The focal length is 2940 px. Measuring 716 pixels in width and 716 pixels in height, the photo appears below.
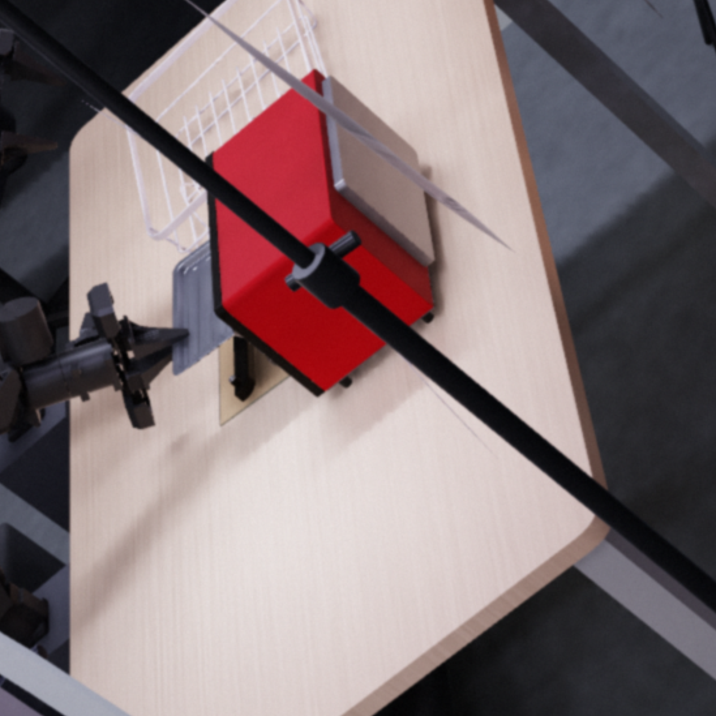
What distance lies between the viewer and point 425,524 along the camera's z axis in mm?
3100

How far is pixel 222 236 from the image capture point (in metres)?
3.39

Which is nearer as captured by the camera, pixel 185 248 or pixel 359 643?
pixel 359 643

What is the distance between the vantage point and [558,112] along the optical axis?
16.276 ft

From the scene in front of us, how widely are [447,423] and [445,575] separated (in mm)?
227

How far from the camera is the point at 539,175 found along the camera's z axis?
488.6 cm

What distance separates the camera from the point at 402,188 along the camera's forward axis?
3.43m

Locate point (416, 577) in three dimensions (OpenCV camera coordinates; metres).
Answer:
(0.061, 0.228, 3.055)

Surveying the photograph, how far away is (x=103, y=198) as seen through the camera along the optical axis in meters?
4.20

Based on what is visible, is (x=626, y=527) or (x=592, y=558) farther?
(x=592, y=558)

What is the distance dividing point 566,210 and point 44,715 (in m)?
2.61

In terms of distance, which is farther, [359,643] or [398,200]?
[398,200]

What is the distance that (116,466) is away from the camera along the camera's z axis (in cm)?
368.5

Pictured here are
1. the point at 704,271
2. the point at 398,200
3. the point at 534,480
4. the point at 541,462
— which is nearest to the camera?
the point at 541,462

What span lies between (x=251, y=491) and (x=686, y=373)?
1047mm

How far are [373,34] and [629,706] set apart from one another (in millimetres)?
954

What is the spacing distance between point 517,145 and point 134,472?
25.18 inches

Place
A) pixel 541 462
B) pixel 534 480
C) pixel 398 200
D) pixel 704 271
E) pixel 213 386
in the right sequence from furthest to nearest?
1. pixel 704 271
2. pixel 213 386
3. pixel 398 200
4. pixel 534 480
5. pixel 541 462

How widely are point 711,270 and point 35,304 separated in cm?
128.5

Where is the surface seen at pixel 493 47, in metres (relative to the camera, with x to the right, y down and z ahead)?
(0.167, -0.382, 3.615)

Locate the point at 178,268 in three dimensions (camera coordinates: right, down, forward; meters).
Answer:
(-0.221, -0.111, 3.611)

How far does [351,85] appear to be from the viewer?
3.84 metres

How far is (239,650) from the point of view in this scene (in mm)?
3222
